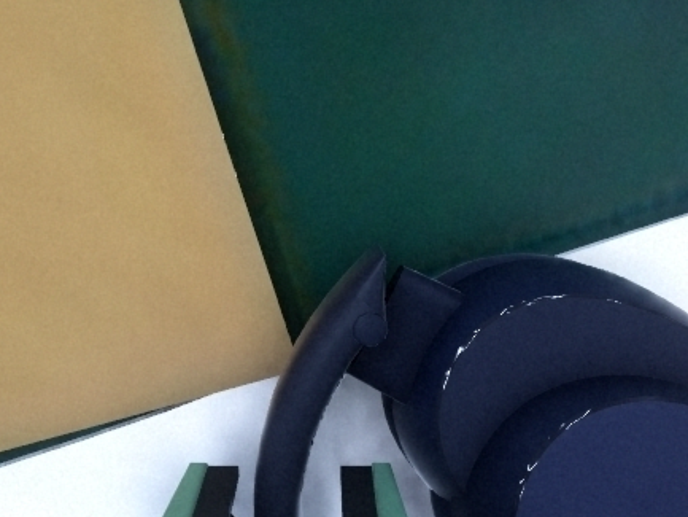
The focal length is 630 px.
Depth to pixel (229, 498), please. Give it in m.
It's 0.135 metres away.
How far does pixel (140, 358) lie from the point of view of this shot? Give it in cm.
Close to 16.6 centimetres.
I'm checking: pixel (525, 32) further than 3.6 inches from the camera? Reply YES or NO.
YES.
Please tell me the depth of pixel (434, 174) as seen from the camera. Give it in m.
About 0.181 metres from the camera.
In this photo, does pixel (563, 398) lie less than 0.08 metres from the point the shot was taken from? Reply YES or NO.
NO.
